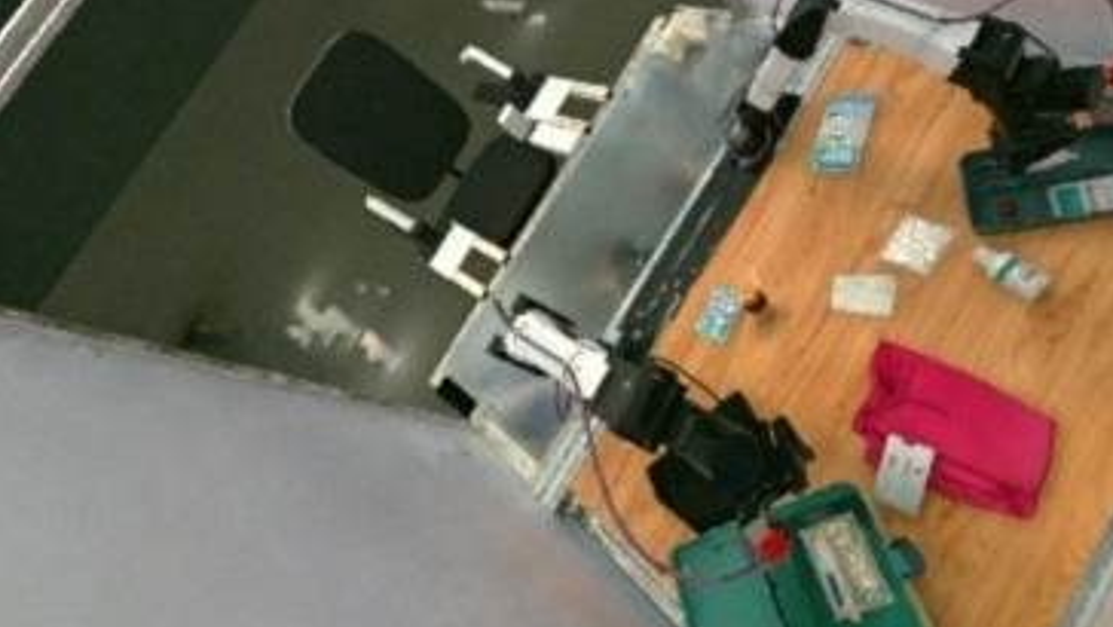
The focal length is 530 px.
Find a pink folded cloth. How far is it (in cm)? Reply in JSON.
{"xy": [976, 423], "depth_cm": 76.1}
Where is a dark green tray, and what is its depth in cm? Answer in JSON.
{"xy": [1105, 145], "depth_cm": 83.3}
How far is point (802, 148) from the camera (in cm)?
111.4
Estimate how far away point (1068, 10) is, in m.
0.890
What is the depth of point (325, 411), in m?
0.916
